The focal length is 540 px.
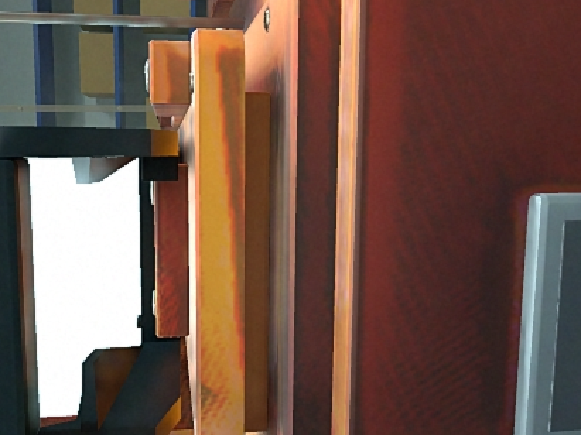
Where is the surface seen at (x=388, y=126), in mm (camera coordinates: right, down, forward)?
(18, -18, 107)

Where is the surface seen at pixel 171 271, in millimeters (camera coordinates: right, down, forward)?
(-36, 16, 159)

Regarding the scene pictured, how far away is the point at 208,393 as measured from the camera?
124mm

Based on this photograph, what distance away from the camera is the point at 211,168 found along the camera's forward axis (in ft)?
0.387

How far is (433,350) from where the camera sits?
0.379 ft

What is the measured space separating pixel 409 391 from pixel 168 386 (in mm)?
66

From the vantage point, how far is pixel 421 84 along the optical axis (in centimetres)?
10.8

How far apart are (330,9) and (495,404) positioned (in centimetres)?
9.0

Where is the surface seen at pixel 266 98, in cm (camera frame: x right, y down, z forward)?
(-0.7, -3.0, 13.5)

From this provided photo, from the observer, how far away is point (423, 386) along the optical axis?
0.380ft

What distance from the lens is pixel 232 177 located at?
11.9 cm

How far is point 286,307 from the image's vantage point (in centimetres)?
12.2

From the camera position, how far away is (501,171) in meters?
0.114

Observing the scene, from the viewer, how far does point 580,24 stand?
0.113 m
